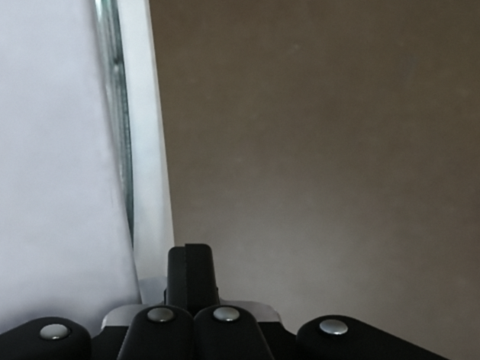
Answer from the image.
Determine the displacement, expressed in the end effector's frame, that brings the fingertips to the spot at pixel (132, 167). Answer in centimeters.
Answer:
left: 3.8 centimeters, then down: 5.9 centimeters, then forward: 33.8 centimeters
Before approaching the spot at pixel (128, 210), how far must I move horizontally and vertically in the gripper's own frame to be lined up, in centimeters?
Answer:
left: 3.9 centimeters, then down: 8.1 centimeters
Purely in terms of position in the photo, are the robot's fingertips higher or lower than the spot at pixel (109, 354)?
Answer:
higher
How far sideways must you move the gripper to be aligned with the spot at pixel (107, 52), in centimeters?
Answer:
left: 6.0 centimeters
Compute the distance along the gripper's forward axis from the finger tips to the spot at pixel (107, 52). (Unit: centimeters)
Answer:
approx. 39.2 centimeters
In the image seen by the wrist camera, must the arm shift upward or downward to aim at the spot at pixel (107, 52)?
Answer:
up
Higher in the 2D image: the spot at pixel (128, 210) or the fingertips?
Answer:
the spot at pixel (128, 210)
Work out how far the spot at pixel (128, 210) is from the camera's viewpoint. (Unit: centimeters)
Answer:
approx. 47.1 centimeters
